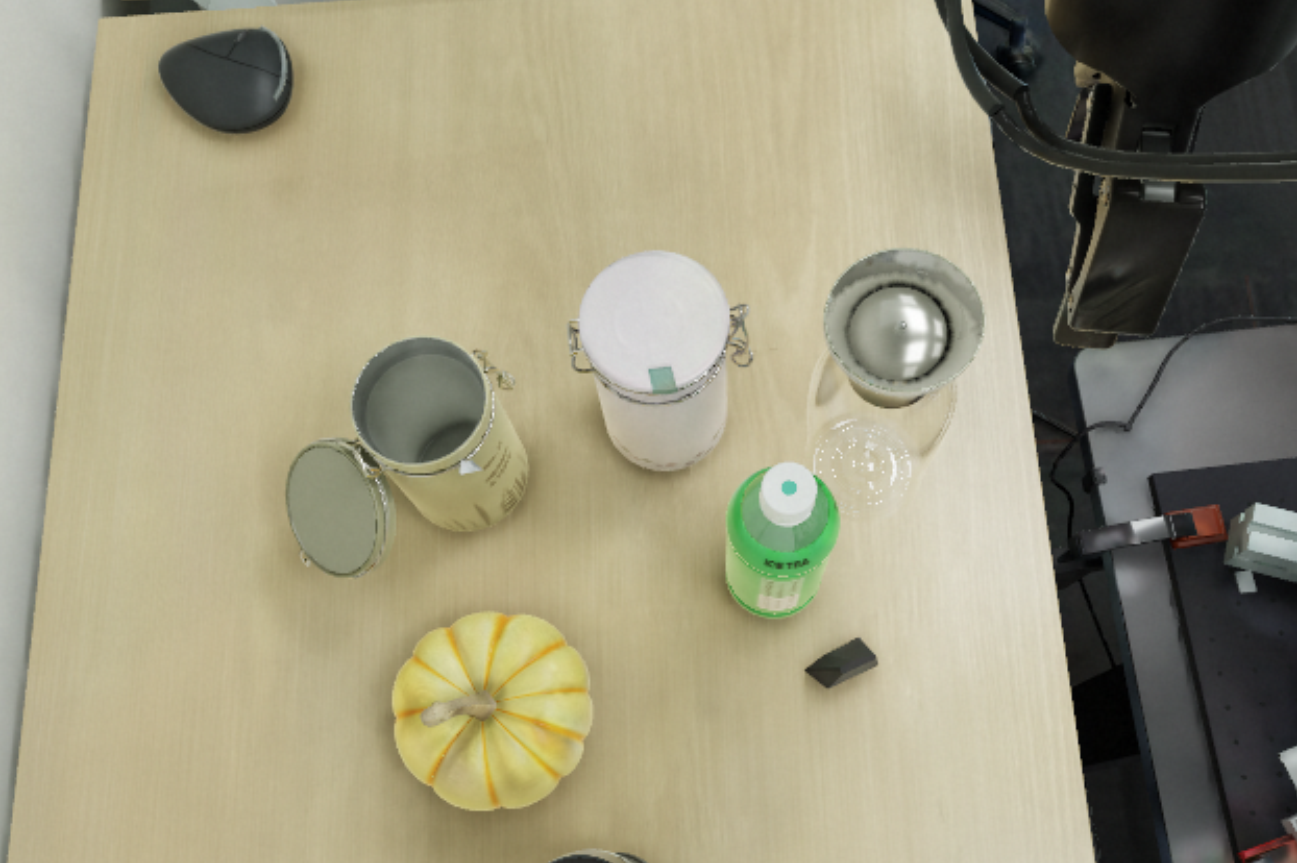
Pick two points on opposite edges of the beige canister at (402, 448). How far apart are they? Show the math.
Real size ≈ 15.9 cm
Endpoints: (285, 495), (504, 409)
Apparent size = √((504 - 285)² + (495 - 409)²) = 235 px
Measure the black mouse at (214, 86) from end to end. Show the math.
Real size ≈ 9.9 cm
Endpoints: (172, 97), (291, 68)
Apparent size = √((291 - 172)² + (97 - 68)²) = 122 px
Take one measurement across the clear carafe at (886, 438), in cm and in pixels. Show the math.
Real size ≈ 8.1 cm
Endpoints: (807, 417), (938, 452)
Apparent size = √((938 - 807)² + (452 - 417)²) = 136 px
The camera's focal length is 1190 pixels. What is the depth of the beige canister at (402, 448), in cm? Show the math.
Depth = focal length · real size / apparent size = 1190 · 15.9 / 235 = 80.5 cm
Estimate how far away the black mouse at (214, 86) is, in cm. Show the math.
Depth = focal length · real size / apparent size = 1190 · 9.9 / 122 = 96.6 cm
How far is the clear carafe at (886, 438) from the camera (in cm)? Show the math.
Depth = focal length · real size / apparent size = 1190 · 8.1 / 136 = 70.9 cm
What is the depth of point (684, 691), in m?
0.82
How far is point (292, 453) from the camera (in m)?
0.89
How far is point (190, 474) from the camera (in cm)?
88.9
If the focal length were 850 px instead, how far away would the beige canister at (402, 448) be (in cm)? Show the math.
Depth = focal length · real size / apparent size = 850 · 15.9 / 235 = 57.5 cm
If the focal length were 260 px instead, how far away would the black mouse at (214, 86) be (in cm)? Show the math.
Depth = focal length · real size / apparent size = 260 · 9.9 / 122 = 21.1 cm
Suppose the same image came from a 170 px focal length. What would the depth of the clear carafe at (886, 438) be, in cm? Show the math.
Depth = focal length · real size / apparent size = 170 · 8.1 / 136 = 10.1 cm
